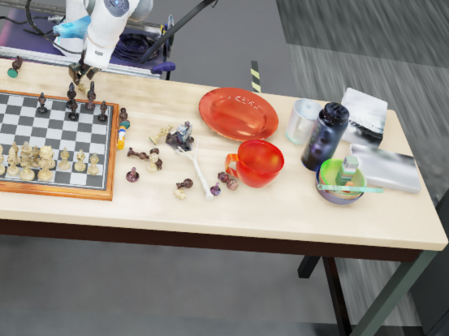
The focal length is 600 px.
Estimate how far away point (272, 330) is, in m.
2.548
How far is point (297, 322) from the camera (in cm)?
260.5
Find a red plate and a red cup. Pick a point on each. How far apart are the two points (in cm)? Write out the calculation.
Red plate: at (226, 119), depth ≈ 188.2 cm
Red cup: at (263, 155), depth ≈ 176.4 cm
Difference in the image plane ≈ 16.0 cm
Depth difference = 188.2 − 176.4 = 11.8 cm
Total distance = √(difference in the image plane² + depth difference²) = √(16.0² + 11.8²) = 19.9 cm
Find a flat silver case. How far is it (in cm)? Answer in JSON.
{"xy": [399, 172], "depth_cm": 186.0}
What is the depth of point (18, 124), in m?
1.635
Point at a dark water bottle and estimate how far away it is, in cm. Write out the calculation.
Pixel: (312, 153)
Edge pixels: (309, 136), (336, 148)
Size in the image = √((336 − 309)² + (148 − 136)²) = 30 px
True size ≈ 8.8 cm
Distance = focal length × true size ÷ size in the image = 600 × 8.8 ÷ 30 = 176.0 cm
